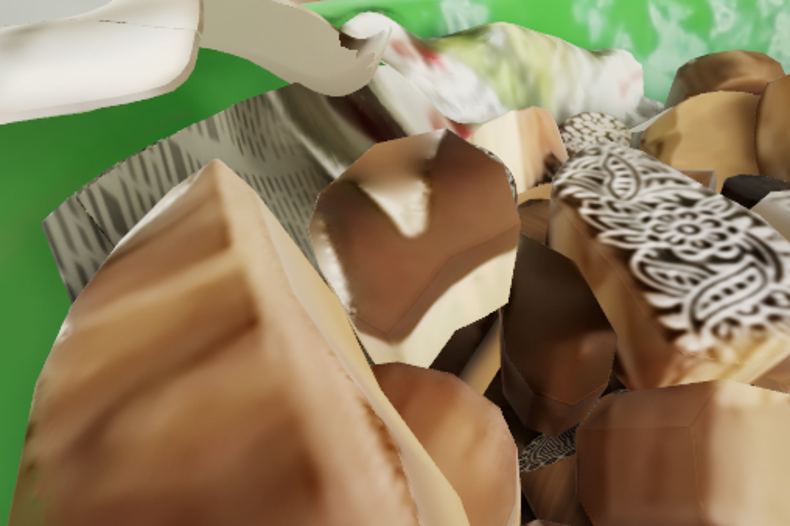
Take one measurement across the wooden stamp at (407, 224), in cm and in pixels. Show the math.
True size ≈ 4.4 cm
Edge pixels: (355, 161), (483, 317)
Size in pixels = √((483 − 355)² + (317 − 161)²) = 202 px
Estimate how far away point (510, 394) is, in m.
0.118
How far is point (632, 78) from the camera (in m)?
0.238
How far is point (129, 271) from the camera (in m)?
0.056
